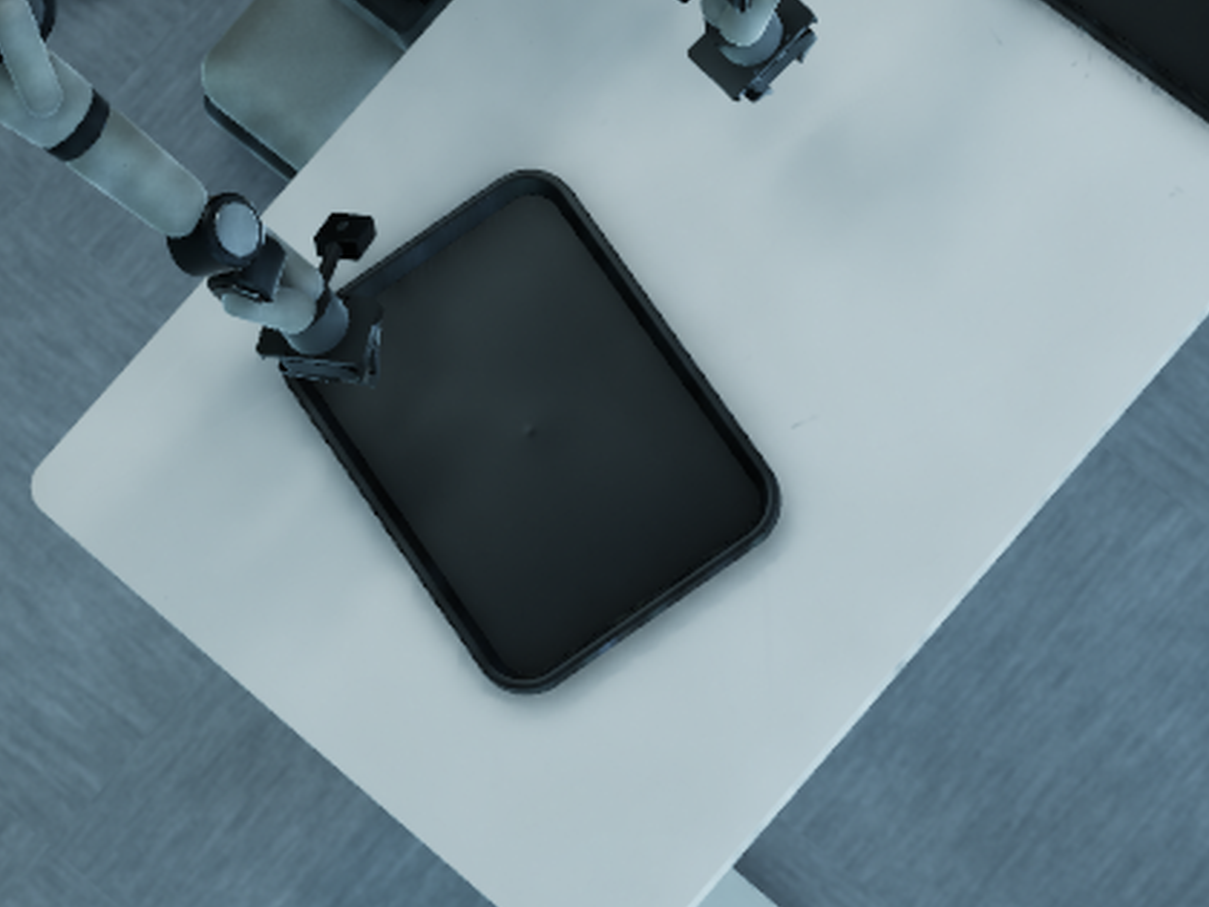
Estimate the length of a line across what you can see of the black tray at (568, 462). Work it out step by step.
Real size ≈ 41.6 cm
Edge pixels: (400, 244), (656, 613)
Size in the image = √((656 - 400)² + (613 - 244)²) = 449 px
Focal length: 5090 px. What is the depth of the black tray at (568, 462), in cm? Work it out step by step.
Depth = focal length × real size / size in the image = 5090 × 41.6 / 449 = 471.6 cm
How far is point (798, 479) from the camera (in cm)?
445.9
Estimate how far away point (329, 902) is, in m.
5.18
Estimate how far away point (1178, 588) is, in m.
5.13
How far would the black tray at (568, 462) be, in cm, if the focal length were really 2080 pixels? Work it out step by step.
Depth = focal length × real size / size in the image = 2080 × 41.6 / 449 = 192.7 cm
